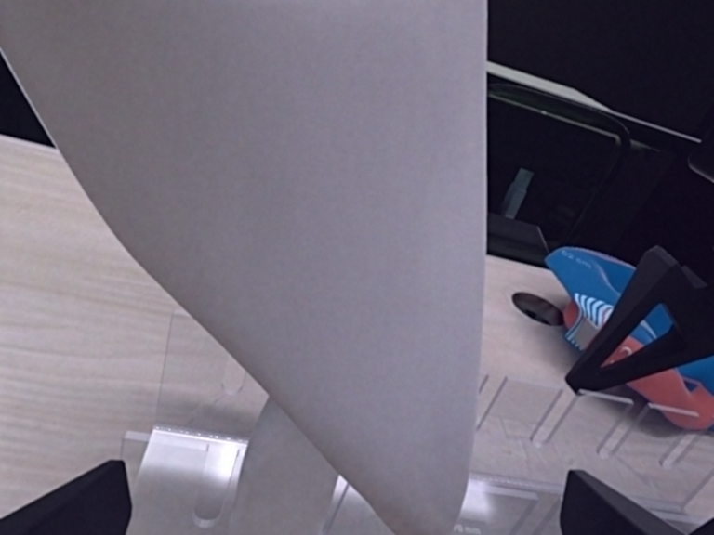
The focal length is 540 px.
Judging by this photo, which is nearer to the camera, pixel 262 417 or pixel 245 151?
pixel 245 151

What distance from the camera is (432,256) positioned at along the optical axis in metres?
0.07

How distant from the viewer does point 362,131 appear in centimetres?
6.2

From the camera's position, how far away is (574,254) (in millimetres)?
473

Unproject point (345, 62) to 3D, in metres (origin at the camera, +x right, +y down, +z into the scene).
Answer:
(-0.001, -0.023, 0.060)

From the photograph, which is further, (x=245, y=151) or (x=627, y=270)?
(x=627, y=270)

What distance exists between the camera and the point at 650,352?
0.906ft

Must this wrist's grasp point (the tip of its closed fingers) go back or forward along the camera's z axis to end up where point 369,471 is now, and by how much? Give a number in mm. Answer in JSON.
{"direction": "back", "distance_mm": 38}

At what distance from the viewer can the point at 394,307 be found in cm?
6.6

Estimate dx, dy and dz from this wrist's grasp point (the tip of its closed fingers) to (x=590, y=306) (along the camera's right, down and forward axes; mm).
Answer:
(172, -17, 283)

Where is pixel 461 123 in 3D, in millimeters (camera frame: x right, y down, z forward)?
(13, -17, 65)

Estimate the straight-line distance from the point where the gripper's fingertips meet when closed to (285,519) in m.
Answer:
0.03

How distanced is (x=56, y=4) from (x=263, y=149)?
0.106 ft

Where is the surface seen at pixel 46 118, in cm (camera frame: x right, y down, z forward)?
(-4.5, -2.2, 7.8)

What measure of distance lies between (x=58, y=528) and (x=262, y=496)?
38mm

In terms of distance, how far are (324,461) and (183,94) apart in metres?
0.09

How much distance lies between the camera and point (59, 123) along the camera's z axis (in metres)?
0.08

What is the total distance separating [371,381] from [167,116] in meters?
0.04

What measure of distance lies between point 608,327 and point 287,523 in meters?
0.20

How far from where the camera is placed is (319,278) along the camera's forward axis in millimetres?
66

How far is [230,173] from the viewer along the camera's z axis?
65 mm

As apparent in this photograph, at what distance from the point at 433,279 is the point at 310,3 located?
3.4 cm

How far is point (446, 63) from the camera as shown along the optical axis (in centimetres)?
6.2

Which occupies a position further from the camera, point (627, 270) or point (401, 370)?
point (627, 270)

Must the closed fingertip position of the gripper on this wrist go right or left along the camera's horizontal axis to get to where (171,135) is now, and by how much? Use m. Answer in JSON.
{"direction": "left", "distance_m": 0.020}

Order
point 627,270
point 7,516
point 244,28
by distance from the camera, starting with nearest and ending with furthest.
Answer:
point 244,28
point 7,516
point 627,270

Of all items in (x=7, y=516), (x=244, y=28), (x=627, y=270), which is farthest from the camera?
(x=627, y=270)
